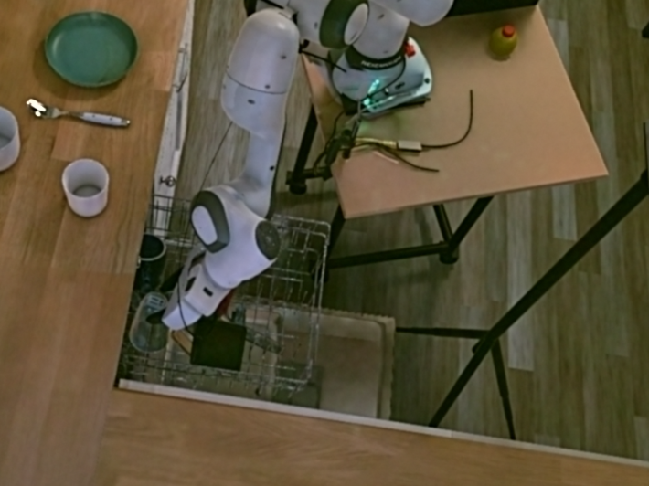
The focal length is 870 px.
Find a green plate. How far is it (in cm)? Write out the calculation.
Position in the image: (111, 44)
Edges: (44, 48), (137, 48)
Apparent size = 137 - 44 = 93 px
Physical size ≈ 18.8 cm
Depth = focal length × physical size / apparent size = 870 × 18.8 / 93 = 175.9 cm
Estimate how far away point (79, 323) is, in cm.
153.9
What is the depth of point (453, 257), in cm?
260.7
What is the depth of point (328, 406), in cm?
216.8
